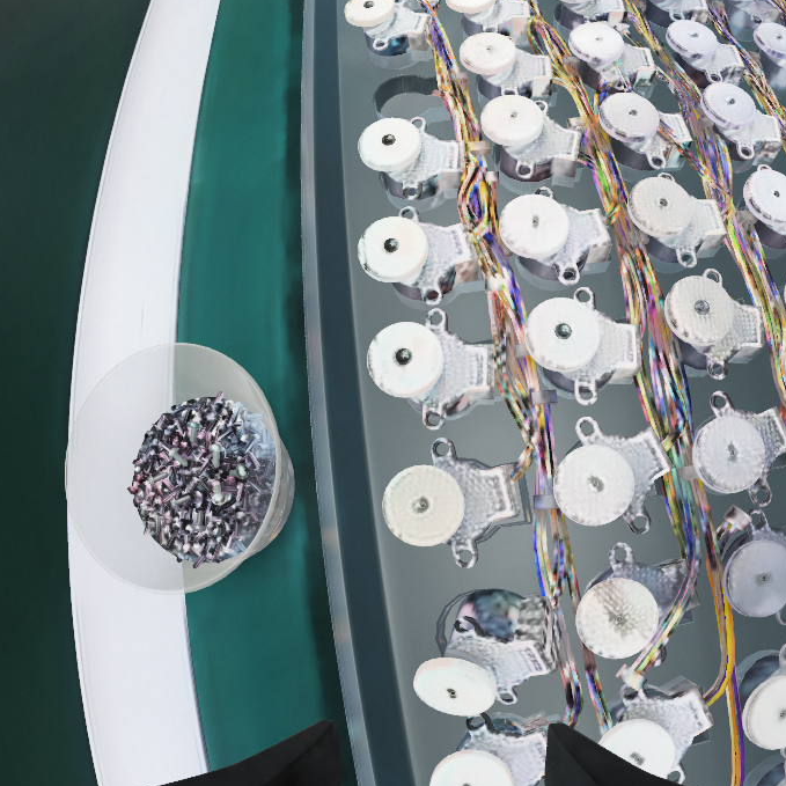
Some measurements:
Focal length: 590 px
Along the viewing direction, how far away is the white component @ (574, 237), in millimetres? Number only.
188

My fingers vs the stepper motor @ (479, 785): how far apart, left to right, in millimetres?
right: 9

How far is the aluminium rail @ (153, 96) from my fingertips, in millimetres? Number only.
304

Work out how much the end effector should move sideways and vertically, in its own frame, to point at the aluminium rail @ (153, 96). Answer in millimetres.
left: 153, then up: 204

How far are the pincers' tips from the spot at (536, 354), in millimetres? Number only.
106

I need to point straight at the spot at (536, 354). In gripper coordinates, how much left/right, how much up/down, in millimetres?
right: 25, then up: 72

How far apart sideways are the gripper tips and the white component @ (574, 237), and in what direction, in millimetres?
right: 41

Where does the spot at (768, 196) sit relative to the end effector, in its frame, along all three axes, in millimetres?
right: 109, then up: 126, then forward: 87

